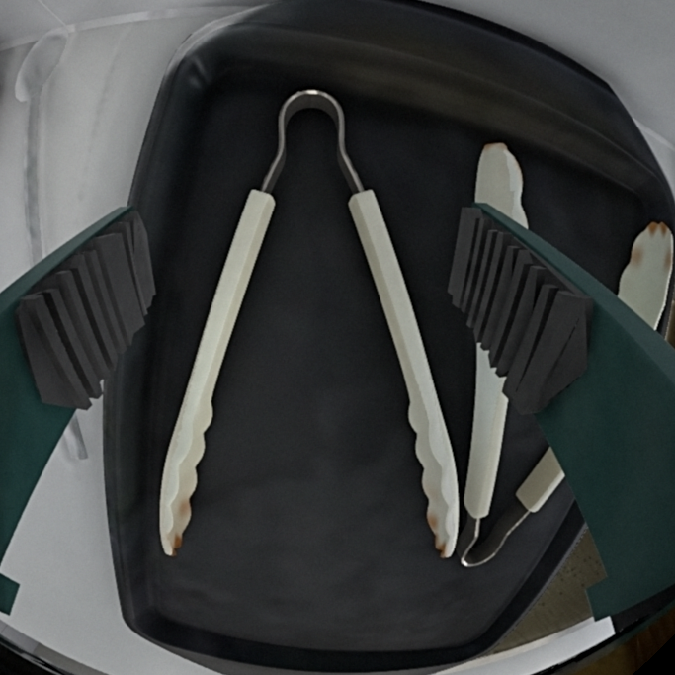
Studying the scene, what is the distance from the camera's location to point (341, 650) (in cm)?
19.8

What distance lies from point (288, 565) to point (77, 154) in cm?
24.3

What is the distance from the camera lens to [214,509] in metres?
0.162

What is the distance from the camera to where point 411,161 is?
135 millimetres

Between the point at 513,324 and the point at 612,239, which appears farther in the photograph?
the point at 612,239

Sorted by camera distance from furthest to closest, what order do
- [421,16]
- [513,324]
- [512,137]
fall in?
[512,137] > [421,16] > [513,324]

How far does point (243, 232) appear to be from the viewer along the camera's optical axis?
0.116m

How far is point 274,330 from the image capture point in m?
0.145

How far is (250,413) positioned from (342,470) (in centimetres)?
5.2

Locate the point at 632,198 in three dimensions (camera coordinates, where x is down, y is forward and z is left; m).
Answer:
(-0.071, 0.149, -0.179)

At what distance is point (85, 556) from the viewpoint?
0.169 meters

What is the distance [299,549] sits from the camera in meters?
0.172

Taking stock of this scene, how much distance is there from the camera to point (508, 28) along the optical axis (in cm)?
10.4

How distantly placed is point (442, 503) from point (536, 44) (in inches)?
8.64

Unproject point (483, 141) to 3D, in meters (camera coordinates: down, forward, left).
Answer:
(-0.086, 0.135, -0.070)

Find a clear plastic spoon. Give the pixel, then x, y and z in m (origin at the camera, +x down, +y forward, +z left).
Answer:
(28,80), at (-0.130, 0.097, 0.162)

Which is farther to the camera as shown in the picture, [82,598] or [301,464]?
[82,598]

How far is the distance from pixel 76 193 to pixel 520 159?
213 millimetres
